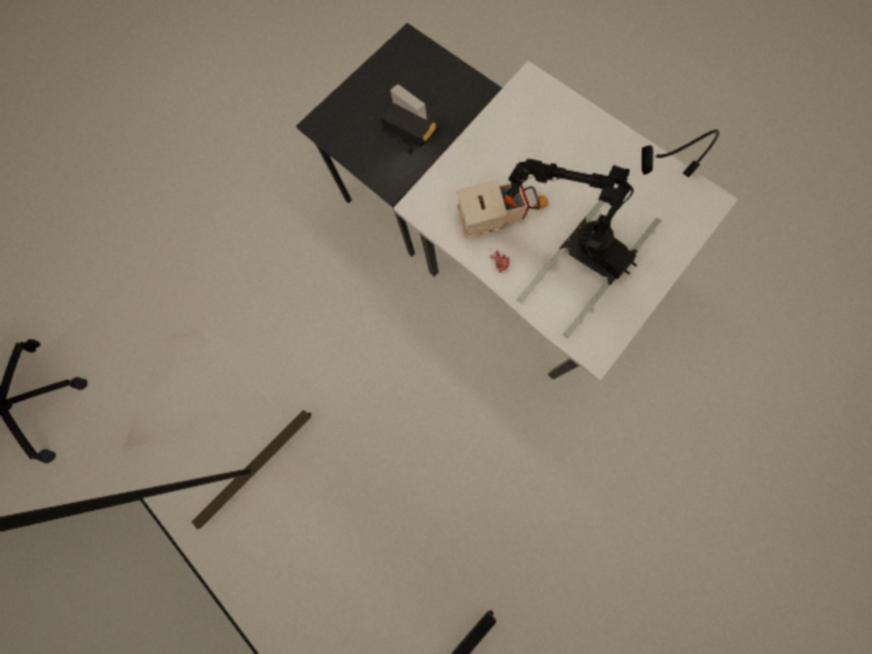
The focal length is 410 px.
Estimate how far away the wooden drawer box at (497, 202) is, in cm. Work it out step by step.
True span ≈ 18.1 cm
Edge pixels: (492, 181), (504, 228)
Span in the image = √((504 − 492)² + (228 − 181)²) = 49 px
Distance = focal length × true span / span in the image = 410 × 18.1 / 49 = 151.4 cm
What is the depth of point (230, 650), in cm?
117.5
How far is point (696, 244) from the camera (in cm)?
152.9
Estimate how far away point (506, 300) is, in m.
1.531
